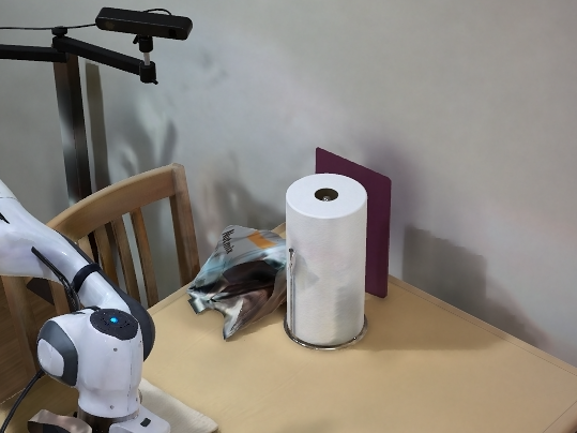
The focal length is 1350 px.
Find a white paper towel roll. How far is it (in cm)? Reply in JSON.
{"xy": [321, 264], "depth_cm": 234.1}
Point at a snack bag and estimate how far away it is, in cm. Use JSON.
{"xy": [246, 251], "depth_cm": 251.2}
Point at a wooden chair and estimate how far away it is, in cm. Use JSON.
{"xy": [108, 199], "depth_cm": 270.0}
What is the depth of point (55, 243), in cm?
205.7
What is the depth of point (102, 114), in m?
3.252
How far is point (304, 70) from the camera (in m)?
2.668
